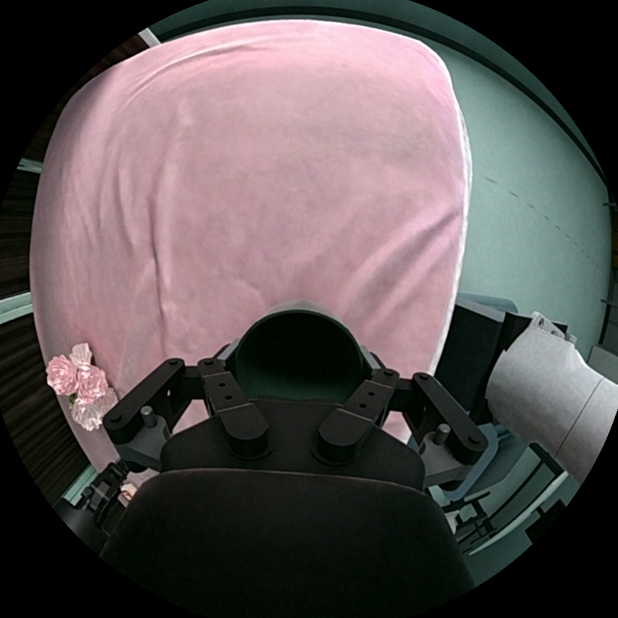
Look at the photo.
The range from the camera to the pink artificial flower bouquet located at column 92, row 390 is 185 mm.
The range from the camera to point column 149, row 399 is 66 mm.
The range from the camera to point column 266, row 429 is 54 mm.
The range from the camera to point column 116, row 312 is 209 mm.
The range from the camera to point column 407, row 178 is 180 mm.
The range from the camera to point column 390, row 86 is 150 mm.
